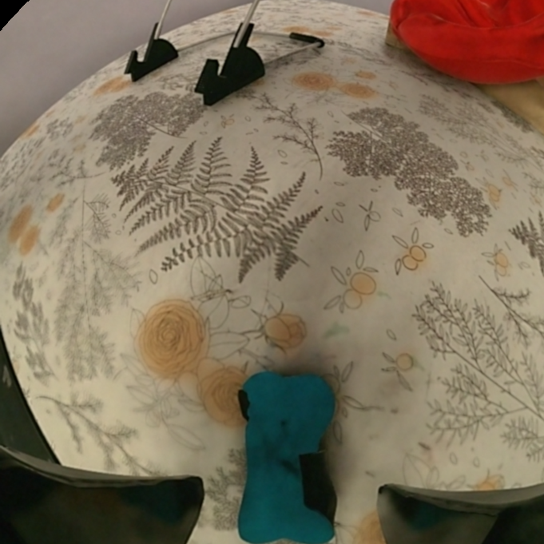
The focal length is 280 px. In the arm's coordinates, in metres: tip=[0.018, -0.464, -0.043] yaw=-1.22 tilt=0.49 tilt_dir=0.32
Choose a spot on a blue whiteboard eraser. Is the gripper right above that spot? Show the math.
Blue whiteboard eraser: at (275, 441)
Spot straight below the gripper: (286, 478)
Gap right in the picture ≈ -0.004 m
Gap up in the picture ≈ 0.014 m
Picture right, in the arm's axes = (cos(yaw), sin(yaw)) = (cos(-1.22), sin(-1.22)) = (0.344, -0.939)
Picture up, in the arm's axes = (-sin(yaw), cos(yaw)) = (0.939, 0.344)
Move = gap right · picture right + gap up · picture up = -0.004 · (0.344, -0.939) + 0.014 · (0.939, 0.344) = (0.012, 0.009) m
Target = tip + move = (0.018, -0.464) + (0.012, 0.009) = (0.030, -0.455) m
Length of the move = √(0.012² + 0.009²) = 0.015 m
Lined up (within 0.02 m)? 0.015 < 0.02, so yes
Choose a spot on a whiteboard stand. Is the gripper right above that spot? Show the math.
Whiteboard stand: at (244, 69)
Spot straight below the gripper: (286, 478)
Gap right in the picture ≈ -0.045 m
Gap up in the picture ≈ 0.273 m
Picture right, in the arm's axes = (cos(yaw), sin(yaw)) = (cos(-1.22), sin(-1.22)) = (0.344, -0.939)
Picture up, in the arm's axes = (-sin(yaw), cos(yaw)) = (0.939, 0.344)
Move = gap right · picture right + gap up · picture up = -0.045 · (0.344, -0.939) + 0.273 · (0.939, 0.344) = (0.241, 0.136) m
Target = tip + move = (0.018, -0.464) + (0.241, 0.136) = (0.259, -0.328) m
Length of the move = √(0.241² + 0.136²) = 0.277 m
Lined up (within 0.02 m)? 0.277 ≥ 0.02, so no
